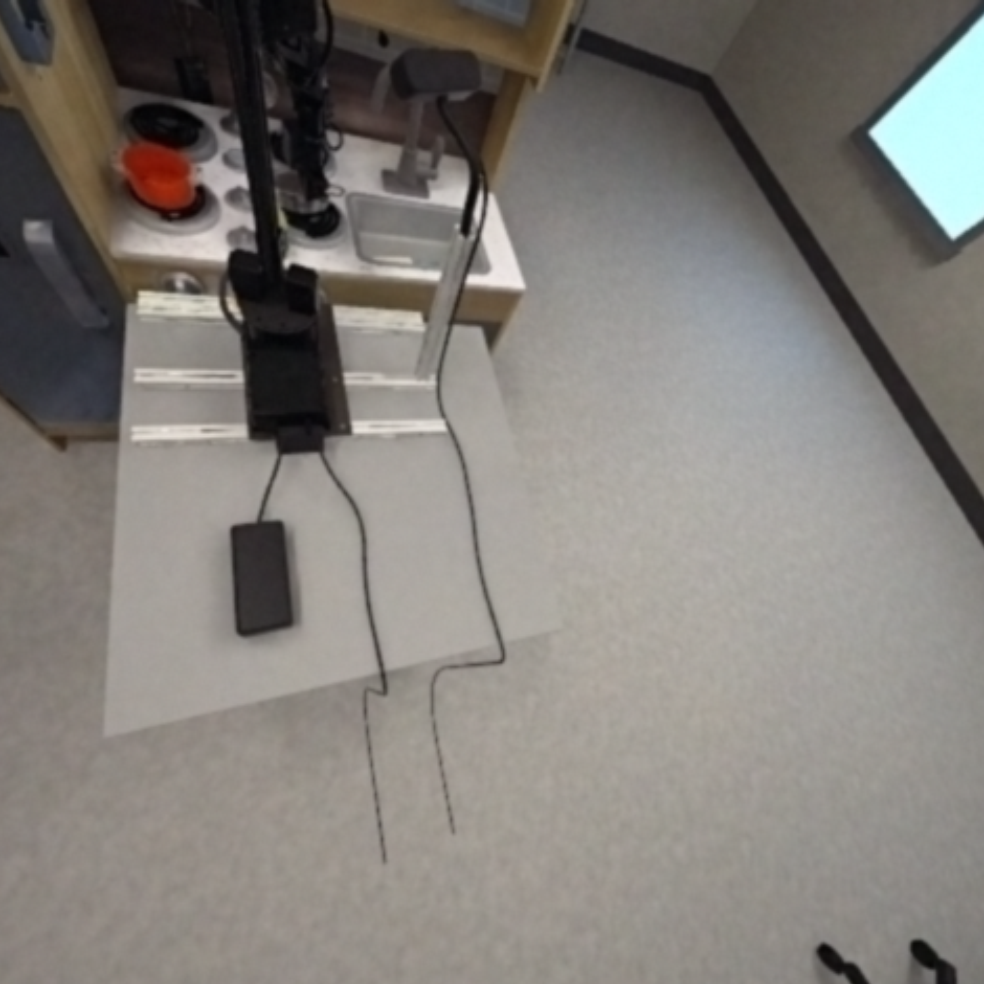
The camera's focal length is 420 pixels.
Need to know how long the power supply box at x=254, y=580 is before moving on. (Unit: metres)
approx. 0.129 m
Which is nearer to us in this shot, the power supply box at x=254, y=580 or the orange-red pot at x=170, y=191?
the power supply box
